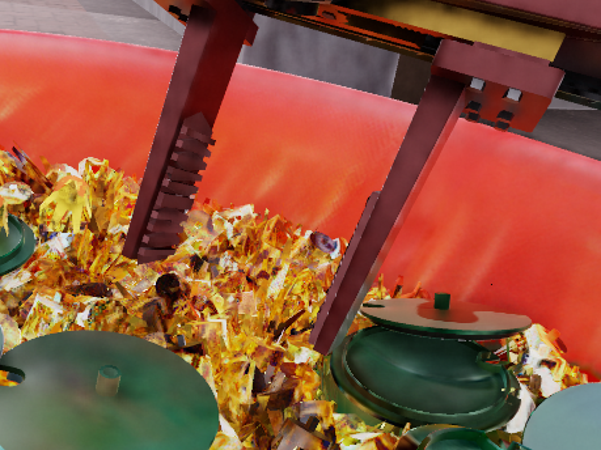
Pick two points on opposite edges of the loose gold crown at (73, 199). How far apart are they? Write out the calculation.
True span: about 3.1 cm
Endpoints: (52, 229), (86, 182)
Apparent span = sqrt((86 - 52)^2 + (229 - 182)^2) = 58 px
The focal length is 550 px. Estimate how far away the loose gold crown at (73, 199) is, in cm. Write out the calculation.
Depth = focal length * true span / apparent span = 550 * 3.1 / 58 = 29.4 cm
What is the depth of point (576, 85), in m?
0.137
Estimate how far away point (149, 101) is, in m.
0.354
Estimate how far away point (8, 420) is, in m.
0.160
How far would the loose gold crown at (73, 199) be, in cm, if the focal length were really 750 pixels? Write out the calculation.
Depth = focal length * true span / apparent span = 750 * 3.1 / 58 = 40.1 cm
